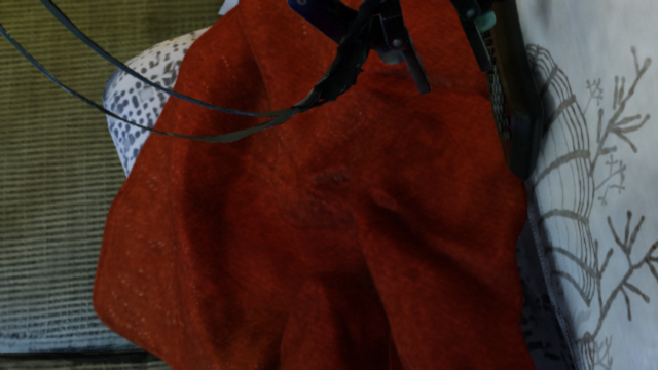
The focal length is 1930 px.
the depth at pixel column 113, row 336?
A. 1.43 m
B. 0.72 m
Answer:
A.
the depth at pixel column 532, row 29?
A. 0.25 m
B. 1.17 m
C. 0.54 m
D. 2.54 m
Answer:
B.
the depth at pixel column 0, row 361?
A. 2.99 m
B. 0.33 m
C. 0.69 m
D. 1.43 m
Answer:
D.
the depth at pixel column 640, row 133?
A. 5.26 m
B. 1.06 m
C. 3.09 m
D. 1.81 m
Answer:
B.
